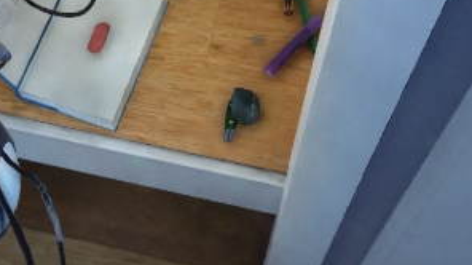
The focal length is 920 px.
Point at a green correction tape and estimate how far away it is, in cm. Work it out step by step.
Position in the image: (239, 102)
Opposite edges: (226, 113), (256, 120)
Apparent span = √((256 − 226)² + (120 − 113)²) = 31 px
True span ≈ 4.4 cm
Distance from the camera = focal length × true span ÷ apparent span = 920 × 4.4 ÷ 31 = 130.6 cm
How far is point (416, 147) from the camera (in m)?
0.82
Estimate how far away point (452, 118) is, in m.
0.75
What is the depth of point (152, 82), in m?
1.38
